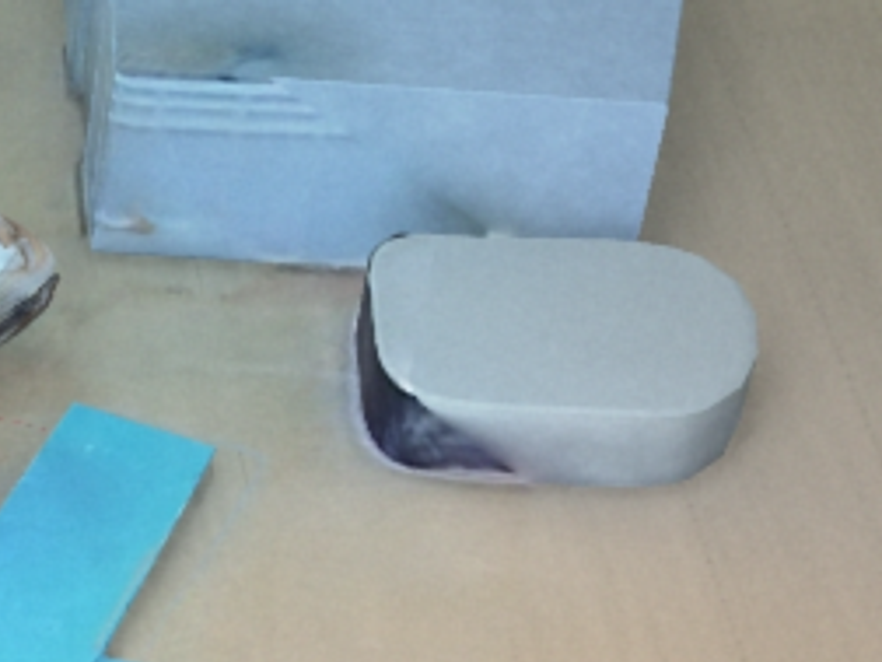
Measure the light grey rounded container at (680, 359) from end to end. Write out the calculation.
Real size: about 35.6 cm
Edge pixels: (357, 354), (752, 367)
Apparent size = sqrt((752 - 357)^2 + (367 - 354)^2) = 395 px
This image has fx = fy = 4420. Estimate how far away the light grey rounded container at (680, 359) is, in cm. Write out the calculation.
Distance from the camera = focal length * real size / apparent size = 4420 * 35.6 / 395 = 398.4 cm
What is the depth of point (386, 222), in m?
4.144
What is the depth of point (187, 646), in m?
3.708
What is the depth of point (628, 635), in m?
3.793
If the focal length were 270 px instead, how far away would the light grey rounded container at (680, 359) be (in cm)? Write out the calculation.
Distance from the camera = focal length * real size / apparent size = 270 * 35.6 / 395 = 24.3 cm
